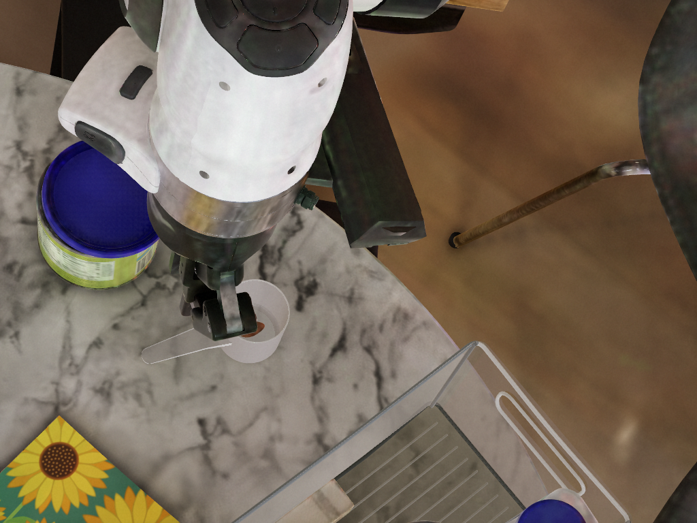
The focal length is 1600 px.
Prompt: Between the spot at pixel (x=269, y=229) and the spot at pixel (x=65, y=62), which is nearer the lens?
Response: the spot at pixel (x=269, y=229)

Prompt: Could you tell me how far apart the spot at pixel (x=325, y=231) and the spot at pixel (x=65, y=62) really are? A rough figure will do.
Response: 45 centimeters

Prompt: Checking: how far is the spot at pixel (x=219, y=366) from my camera right now? A rough figure will do.
Response: 109 centimeters

Prompt: The spot at pixel (x=374, y=297) is how far from the camera? A rough figure will do.
Response: 113 centimeters

Prompt: Guess how far the spot at pixel (x=325, y=231) is from the lens. A rough figure will do.
Response: 114 centimeters

Prompt: The spot at pixel (x=62, y=516) — depth? A rough figure will do.
Response: 103 centimeters

